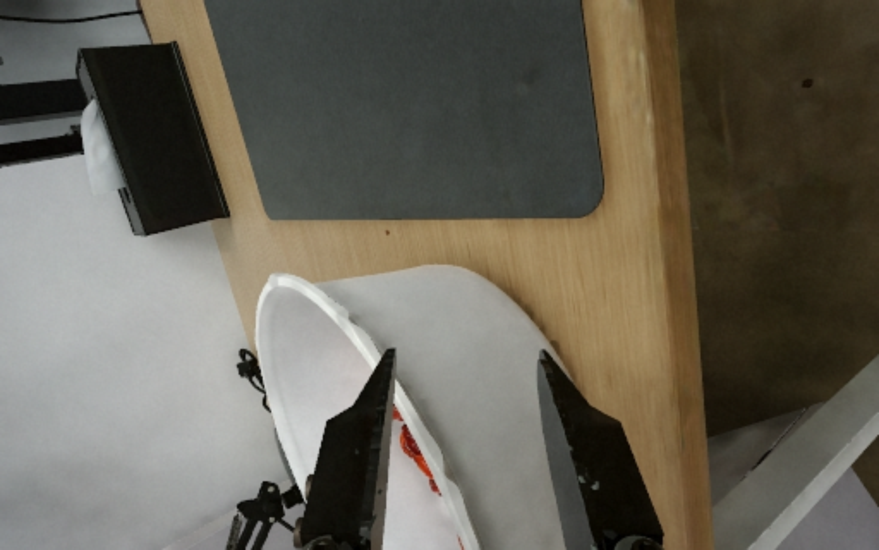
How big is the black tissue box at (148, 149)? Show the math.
Physical size ≈ 19.8 cm
Edges: (125, 46), (167, 229)
Apparent size = √((167 − 125)² + (229 − 46)²) = 188 px
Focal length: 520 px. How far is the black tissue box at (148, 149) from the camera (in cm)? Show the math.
Distance = focal length × physical size ÷ apparent size = 520 × 19.8 ÷ 188 = 54.8 cm
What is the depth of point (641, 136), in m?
0.182
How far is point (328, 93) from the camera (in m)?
0.343
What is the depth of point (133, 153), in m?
0.566
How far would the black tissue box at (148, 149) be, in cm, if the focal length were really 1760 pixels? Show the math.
Distance = focal length × physical size ÷ apparent size = 1760 × 19.8 ÷ 188 = 185.4 cm
